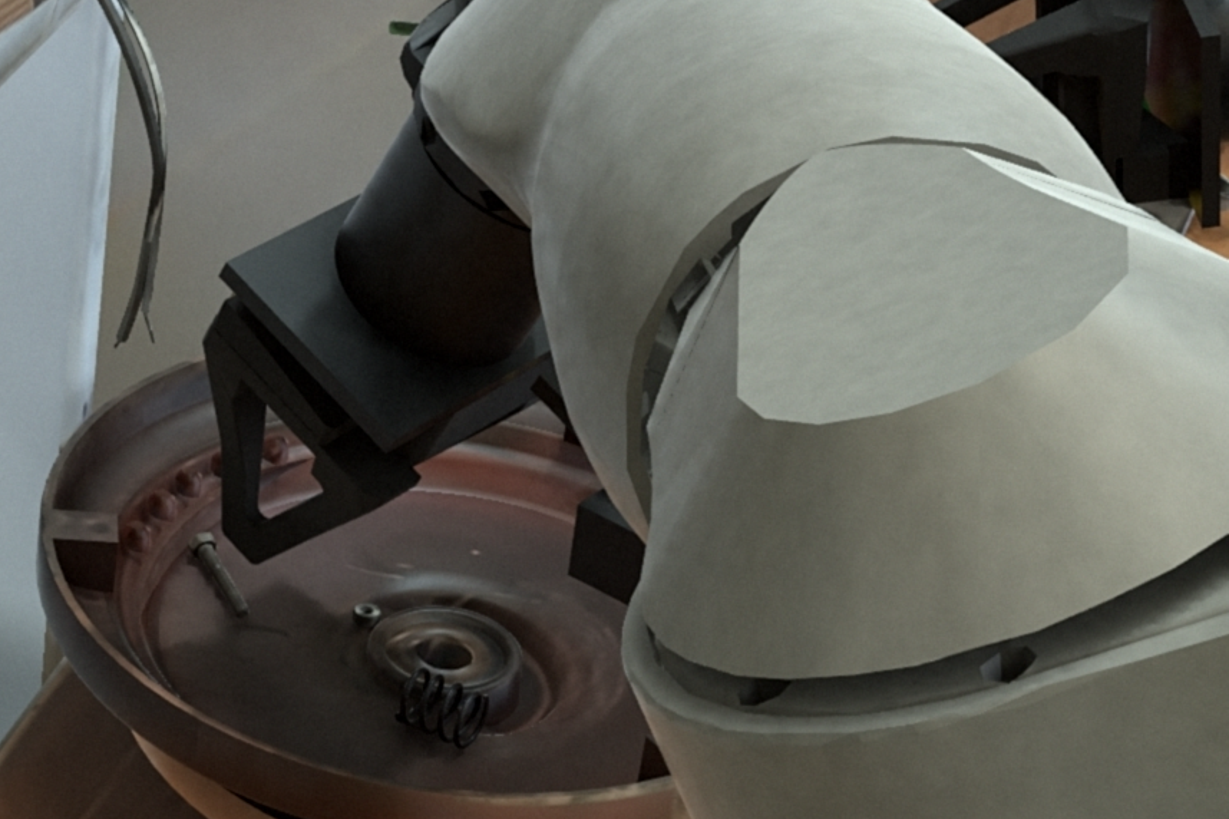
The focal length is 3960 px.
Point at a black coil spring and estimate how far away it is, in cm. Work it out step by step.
Position in the image: (459, 733)
Endpoints: (403, 690), (483, 725)
Size in pixels = √((483 - 403)² + (725 - 690)²) = 87 px
Physical size ≈ 2.5 cm
Depth = focal length · physical size / size in pixels = 3960 · 2.5 / 87 = 113.8 cm
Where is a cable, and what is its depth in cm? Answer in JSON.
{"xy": [125, 327], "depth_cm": 108.5}
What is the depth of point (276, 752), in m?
1.018
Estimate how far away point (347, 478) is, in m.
1.034
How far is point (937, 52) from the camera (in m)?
0.693
